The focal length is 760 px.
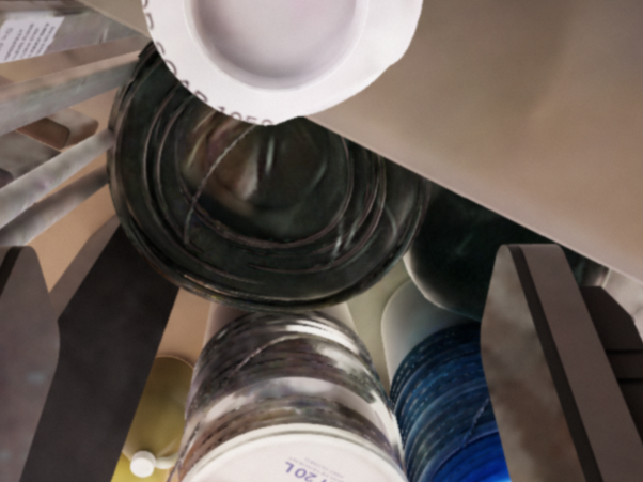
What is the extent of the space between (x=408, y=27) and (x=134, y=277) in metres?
0.948

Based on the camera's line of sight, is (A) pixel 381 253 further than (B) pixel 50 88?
Yes

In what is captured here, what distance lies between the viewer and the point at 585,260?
1.033m

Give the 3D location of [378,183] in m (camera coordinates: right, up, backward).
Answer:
(0.075, 0.076, -1.002)

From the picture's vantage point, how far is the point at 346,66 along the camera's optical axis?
0.233m

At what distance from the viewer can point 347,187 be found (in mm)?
1001

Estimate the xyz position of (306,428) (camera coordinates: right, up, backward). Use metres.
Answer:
(-0.018, -0.211, -0.864)

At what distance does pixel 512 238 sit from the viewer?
101.9 cm

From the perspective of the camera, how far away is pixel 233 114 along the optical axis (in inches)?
9.87

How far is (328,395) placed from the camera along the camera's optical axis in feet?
3.163

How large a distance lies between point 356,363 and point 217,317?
0.289 meters

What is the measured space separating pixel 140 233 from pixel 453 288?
0.438m

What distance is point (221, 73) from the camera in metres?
0.184

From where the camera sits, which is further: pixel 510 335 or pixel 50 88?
pixel 50 88

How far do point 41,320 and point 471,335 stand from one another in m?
1.128

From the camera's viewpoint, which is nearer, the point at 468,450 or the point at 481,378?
the point at 468,450

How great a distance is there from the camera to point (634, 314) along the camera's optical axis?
1.152 meters
